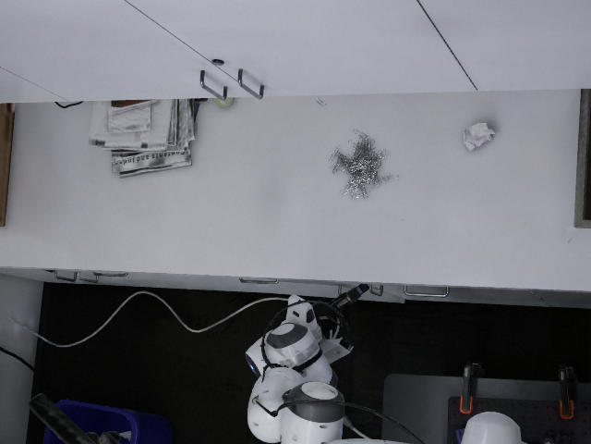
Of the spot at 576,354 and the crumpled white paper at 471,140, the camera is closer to the crumpled white paper at 471,140.
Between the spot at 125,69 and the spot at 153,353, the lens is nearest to the spot at 125,69.
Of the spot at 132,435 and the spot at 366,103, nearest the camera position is the spot at 366,103.
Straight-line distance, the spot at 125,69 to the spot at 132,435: 5.0 ft.
